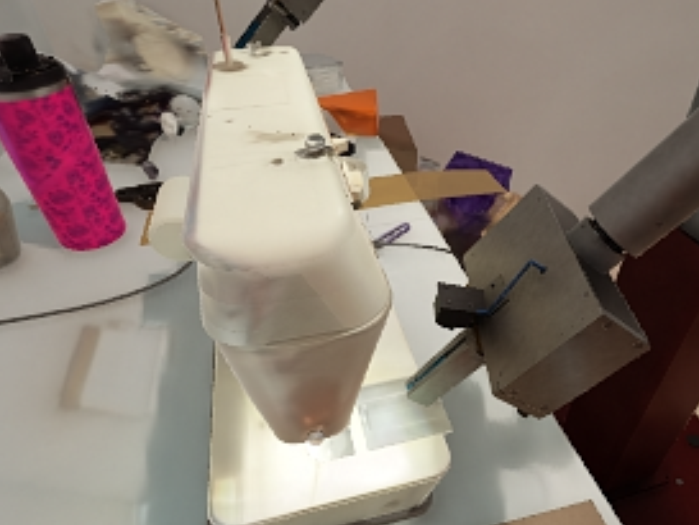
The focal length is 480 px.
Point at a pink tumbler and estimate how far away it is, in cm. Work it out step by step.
Pixel: (60, 160)
Endpoints: (23, 89), (111, 243)
Span in pixels = √((111 - 23)² + (243 - 89)²) = 177 px
Real span ≈ 21.6 cm
Distance = focal length × real span / span in pixels = 480 × 21.6 / 177 = 58.6 cm
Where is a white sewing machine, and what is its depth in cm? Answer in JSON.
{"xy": [295, 436], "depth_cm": 30.2}
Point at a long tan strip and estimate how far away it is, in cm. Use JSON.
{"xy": [472, 185], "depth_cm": 85.7}
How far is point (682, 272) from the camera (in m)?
0.592
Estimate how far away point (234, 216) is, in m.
0.240
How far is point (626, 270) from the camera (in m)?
0.689
